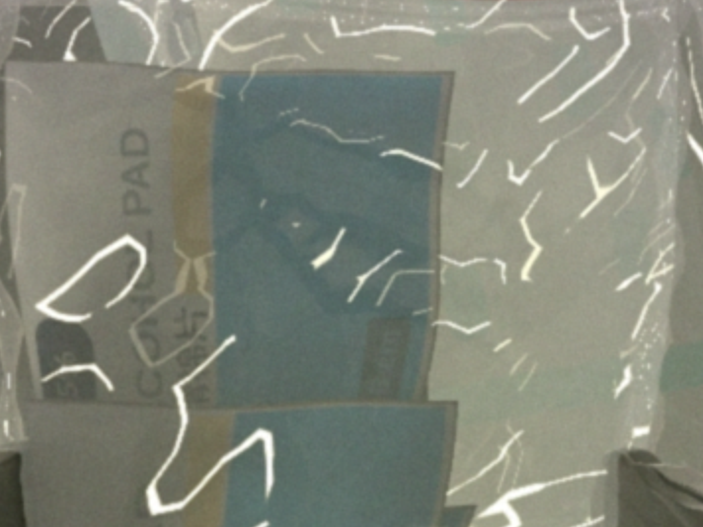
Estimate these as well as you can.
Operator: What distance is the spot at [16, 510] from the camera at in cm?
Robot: 9.2 cm
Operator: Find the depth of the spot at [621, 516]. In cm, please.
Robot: 9.7 cm
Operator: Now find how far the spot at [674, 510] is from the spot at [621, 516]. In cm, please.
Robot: 1.8 cm
